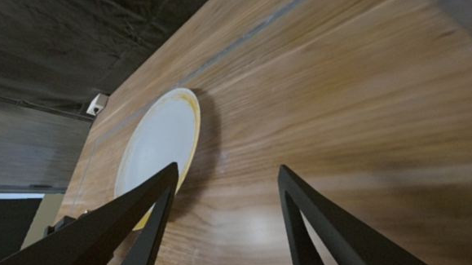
> how far the surface at <433, 154> from gripper fingers
Approximately 6 inches.
> Along the tool's pointing axis, how far past the tip is the surface at <212, 120>?
Approximately 7 inches.
> You're trying to reach the surface at <212, 120>. Move left or right?
Left.
